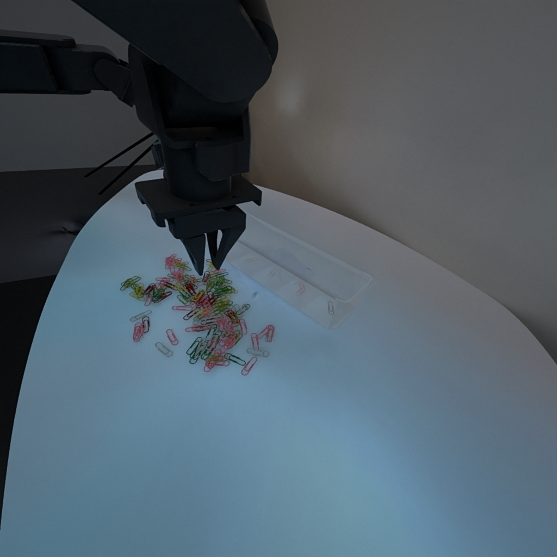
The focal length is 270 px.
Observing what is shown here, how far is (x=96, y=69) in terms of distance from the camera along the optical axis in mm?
467

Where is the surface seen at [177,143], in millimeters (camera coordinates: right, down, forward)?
(-72, -96, 190)

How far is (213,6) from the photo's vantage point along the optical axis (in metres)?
0.11

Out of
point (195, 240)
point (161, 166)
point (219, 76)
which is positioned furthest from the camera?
point (161, 166)

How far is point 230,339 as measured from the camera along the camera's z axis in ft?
1.10

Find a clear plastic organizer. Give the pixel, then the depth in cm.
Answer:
[260,250], 43.4 cm

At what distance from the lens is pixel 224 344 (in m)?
0.33

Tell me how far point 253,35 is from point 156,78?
0.08 metres

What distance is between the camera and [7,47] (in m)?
0.41

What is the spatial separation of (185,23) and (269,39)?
0.05m

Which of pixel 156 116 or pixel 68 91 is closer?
pixel 156 116

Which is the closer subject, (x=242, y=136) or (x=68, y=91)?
(x=242, y=136)

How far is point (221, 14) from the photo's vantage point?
112mm

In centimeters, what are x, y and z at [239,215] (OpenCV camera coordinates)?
(-3.8, -6.1, 25.7)

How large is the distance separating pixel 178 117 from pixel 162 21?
0.08 metres

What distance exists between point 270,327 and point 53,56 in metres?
0.57

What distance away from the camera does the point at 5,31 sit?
1.384 feet

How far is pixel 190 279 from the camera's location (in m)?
0.41
